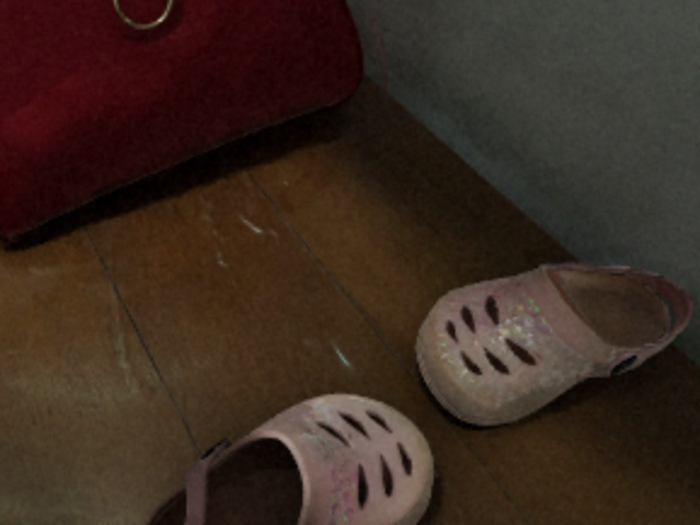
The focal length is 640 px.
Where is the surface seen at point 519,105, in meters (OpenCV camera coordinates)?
(0.123, -0.118, 0.503)

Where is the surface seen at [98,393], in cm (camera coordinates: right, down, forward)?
(-15.1, 7.8, 36.9)

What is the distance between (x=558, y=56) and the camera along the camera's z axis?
17.95 inches

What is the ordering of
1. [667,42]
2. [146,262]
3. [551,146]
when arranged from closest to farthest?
[667,42] → [146,262] → [551,146]

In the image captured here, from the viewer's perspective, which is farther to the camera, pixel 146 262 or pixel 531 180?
pixel 531 180

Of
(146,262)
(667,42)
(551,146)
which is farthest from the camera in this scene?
(551,146)

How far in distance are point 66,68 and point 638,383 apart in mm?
388

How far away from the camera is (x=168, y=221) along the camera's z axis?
1.509 feet

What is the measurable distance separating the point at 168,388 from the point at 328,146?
0.804 ft

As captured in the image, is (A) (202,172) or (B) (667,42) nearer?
(B) (667,42)

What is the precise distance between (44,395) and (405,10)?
42.7 cm

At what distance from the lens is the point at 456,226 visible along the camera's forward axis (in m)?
0.483

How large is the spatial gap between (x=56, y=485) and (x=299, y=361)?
0.507 ft

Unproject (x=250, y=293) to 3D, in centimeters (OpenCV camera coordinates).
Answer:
(-6.8, 2.1, 42.6)

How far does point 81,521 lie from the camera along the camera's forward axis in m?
0.323

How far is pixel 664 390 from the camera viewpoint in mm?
412

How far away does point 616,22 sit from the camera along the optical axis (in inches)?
16.20

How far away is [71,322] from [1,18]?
0.188 meters

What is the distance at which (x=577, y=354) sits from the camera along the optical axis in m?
0.366

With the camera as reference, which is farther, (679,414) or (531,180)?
(531,180)

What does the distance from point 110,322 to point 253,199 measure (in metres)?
0.144

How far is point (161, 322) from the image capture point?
40.4cm

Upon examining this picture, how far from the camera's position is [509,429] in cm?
38.5
